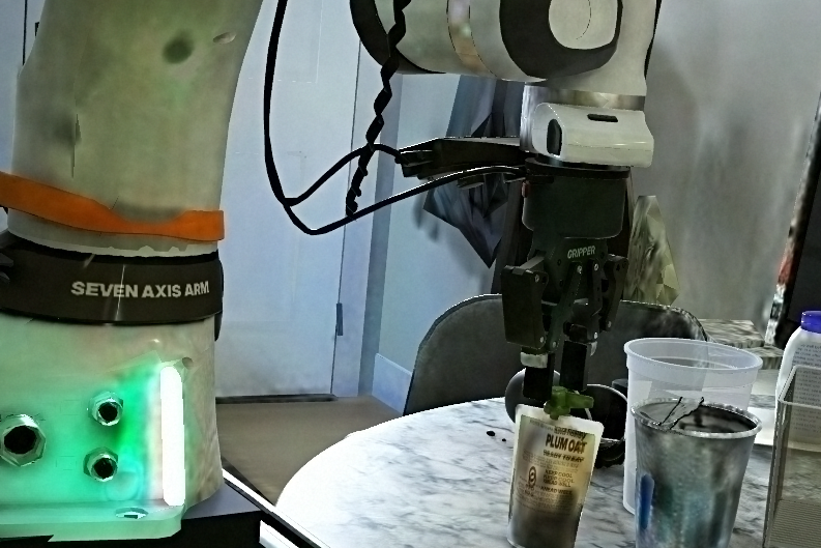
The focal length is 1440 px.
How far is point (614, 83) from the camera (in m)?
1.00
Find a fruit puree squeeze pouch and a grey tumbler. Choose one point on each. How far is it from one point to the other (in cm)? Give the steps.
Fruit puree squeeze pouch: pixel (547, 432), depth: about 109.5 cm
Grey tumbler: pixel (683, 455), depth: about 102.5 cm
Offset in the image plane: about 9.7 cm
Depth offset = 109.5 - 102.5 = 7.0 cm
Total distance = sqrt(offset in the image plane^2 + depth offset^2) = sqrt(9.7^2 + 7.0^2) = 12.0 cm
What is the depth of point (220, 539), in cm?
77.0
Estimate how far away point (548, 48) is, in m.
0.93
